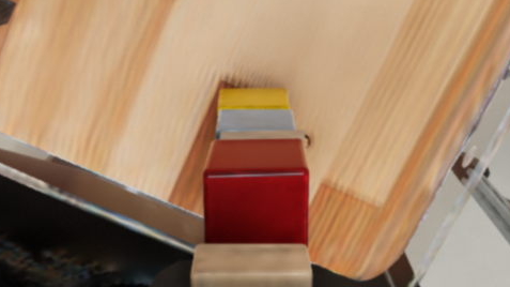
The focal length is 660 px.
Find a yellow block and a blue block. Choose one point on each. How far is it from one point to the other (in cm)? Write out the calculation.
Yellow block: pixel (262, 96), depth ≈ 27.1 cm
Blue block: pixel (260, 123), depth ≈ 23.9 cm
Gap in the image plane ≈ 1.0 cm
Depth gap = 27.1 − 23.9 = 3.2 cm
Distance = √(gap in the image plane² + depth gap²) = √(1.0² + 3.2²) = 3.4 cm
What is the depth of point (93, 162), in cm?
29.6
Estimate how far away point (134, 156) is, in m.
0.295
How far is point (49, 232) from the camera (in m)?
0.502
